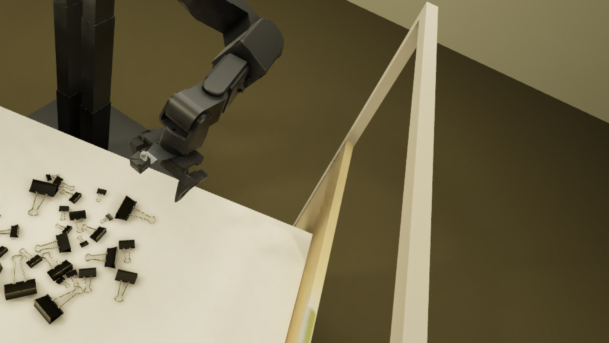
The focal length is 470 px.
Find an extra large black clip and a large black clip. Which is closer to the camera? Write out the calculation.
Extra large black clip: pixel (129, 203), depth ≈ 108.6 cm
Large black clip: pixel (66, 268), depth ≈ 94.5 cm
Depths: 94.5 < 108.6
Closer: large black clip
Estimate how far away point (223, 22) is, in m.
1.061
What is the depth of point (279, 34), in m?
1.080
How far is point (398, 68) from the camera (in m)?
1.113
